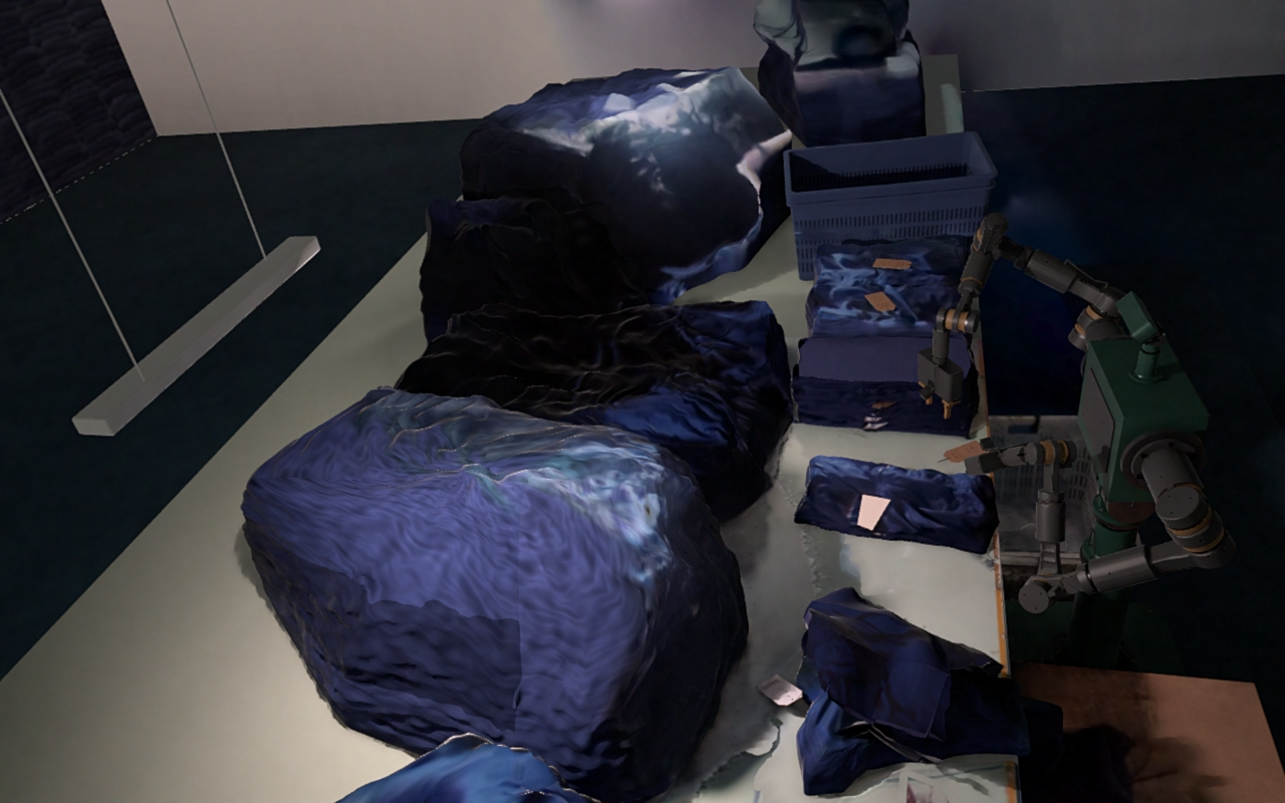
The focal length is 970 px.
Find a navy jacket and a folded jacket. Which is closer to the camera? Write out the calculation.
Navy jacket: at (857, 648), depth ≈ 198.1 cm
Folded jacket: at (950, 524), depth ≈ 245.8 cm
Comparison: 198.1 < 245.8
Closer to the camera: navy jacket
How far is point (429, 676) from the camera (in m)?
2.058
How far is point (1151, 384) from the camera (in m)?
2.159
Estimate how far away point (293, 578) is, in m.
2.318
